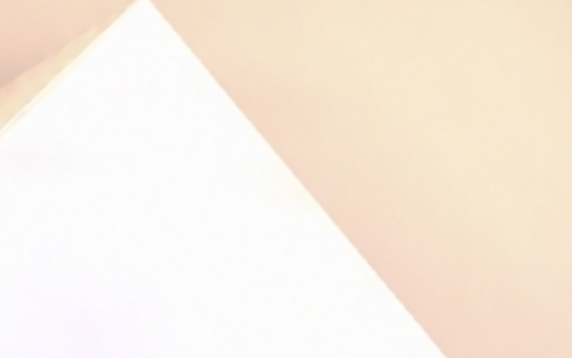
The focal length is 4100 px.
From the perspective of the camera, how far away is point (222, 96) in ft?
3.363

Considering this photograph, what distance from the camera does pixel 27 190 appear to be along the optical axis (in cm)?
98.5

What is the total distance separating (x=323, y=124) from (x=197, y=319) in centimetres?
16.7

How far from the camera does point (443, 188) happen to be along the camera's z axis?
117.3cm

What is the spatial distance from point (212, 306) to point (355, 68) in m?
0.181

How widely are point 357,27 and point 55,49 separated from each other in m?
0.103

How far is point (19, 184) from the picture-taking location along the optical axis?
984 millimetres

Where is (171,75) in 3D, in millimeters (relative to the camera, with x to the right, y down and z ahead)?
(-28, -26, 1018)

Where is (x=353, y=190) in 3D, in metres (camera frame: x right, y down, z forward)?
(0.019, 0.003, 1.155)

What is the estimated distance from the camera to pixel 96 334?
0.983 m

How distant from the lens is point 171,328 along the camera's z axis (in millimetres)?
995

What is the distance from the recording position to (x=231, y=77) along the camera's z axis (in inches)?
45.03

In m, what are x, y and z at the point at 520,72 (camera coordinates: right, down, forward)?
(0.069, -0.031, 1.202)

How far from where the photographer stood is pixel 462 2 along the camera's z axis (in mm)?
1198

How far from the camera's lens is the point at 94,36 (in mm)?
1017

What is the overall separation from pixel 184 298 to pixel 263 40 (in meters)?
0.169
